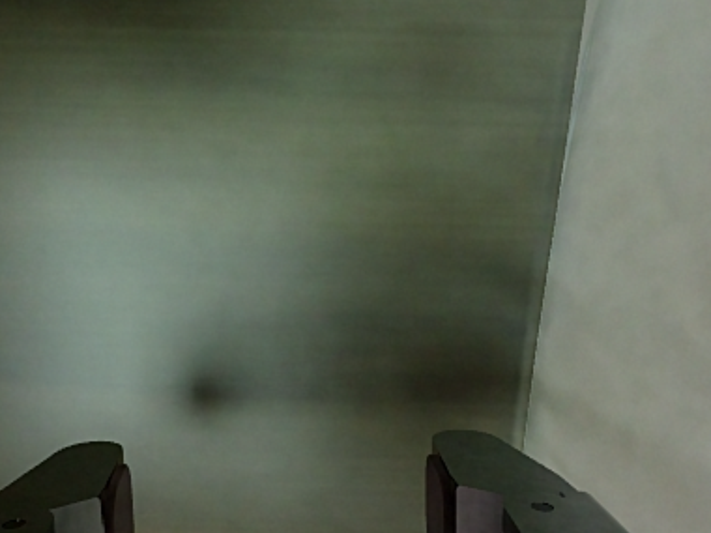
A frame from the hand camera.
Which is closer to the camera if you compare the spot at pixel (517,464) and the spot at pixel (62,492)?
The spot at pixel (62,492)

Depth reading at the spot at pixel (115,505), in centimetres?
~15.4 cm

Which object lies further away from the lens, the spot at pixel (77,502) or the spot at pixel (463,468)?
The spot at pixel (463,468)

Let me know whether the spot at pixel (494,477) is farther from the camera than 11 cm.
Yes

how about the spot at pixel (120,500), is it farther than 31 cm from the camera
No

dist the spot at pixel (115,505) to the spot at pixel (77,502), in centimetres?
~1.2 cm

